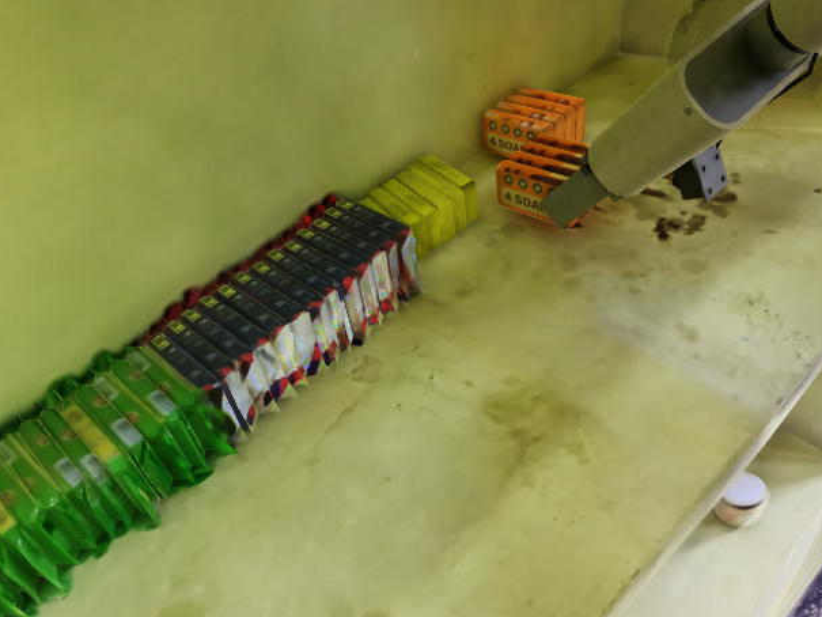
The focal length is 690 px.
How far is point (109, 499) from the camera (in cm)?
43.1
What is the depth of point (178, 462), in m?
0.453
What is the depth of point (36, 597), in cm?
42.4
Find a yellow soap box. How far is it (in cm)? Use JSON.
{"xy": [454, 178], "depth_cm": 58.2}
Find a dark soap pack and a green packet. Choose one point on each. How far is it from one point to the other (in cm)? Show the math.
Dark soap pack: pixel (204, 305), depth ≈ 50.6 cm
Green packet: pixel (174, 383), depth ≈ 46.1 cm
Offset across the image ≈ 5.8 cm
Depth offset = 50.6 - 46.1 = 4.5 cm
Total distance = sqrt(offset across the image^2 + depth offset^2) = sqrt(5.8^2 + 4.5^2) = 7.3 cm
